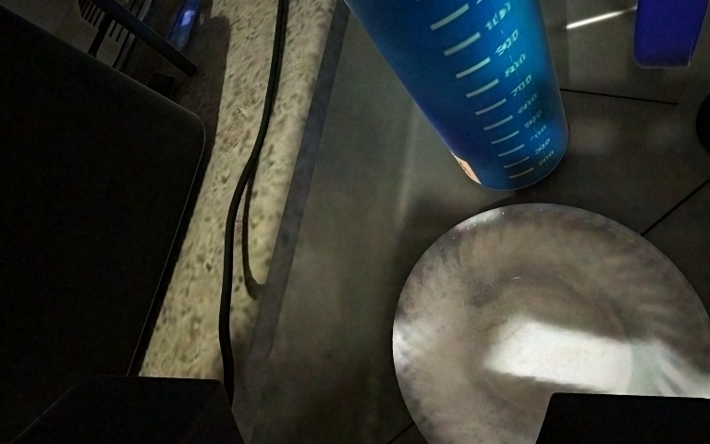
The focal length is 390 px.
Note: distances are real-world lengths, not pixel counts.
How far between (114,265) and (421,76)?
212 mm

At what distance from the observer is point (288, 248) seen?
242 mm

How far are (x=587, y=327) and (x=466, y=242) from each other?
0.317 ft

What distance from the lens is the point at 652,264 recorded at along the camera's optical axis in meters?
0.22

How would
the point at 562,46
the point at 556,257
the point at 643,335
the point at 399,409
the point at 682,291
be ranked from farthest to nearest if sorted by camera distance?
the point at 562,46 > the point at 399,409 > the point at 556,257 > the point at 643,335 > the point at 682,291

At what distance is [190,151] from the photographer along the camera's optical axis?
11.01 inches

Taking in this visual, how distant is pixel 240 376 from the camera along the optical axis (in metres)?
0.21

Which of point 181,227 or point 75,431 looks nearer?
point 75,431

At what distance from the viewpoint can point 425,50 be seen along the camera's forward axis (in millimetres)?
192

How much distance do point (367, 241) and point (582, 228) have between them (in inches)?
6.36

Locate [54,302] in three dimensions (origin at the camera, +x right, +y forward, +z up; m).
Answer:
(-0.163, 0.210, -0.043)

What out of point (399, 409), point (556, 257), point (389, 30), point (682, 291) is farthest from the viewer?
point (399, 409)

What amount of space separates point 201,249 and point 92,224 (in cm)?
6.2

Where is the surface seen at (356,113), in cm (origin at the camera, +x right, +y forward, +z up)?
(0.1, 32.7, 9.2)

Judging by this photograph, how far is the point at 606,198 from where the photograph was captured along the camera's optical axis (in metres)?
0.29

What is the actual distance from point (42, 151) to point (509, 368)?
321 mm

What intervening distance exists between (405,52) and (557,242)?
0.553 ft

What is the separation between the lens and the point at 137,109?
9.91 inches

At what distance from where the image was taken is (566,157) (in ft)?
1.02

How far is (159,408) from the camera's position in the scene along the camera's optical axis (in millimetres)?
44

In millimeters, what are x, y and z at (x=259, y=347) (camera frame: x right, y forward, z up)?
(-55, 221, -72)

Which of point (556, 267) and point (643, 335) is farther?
point (556, 267)

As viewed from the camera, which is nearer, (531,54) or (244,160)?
(531,54)
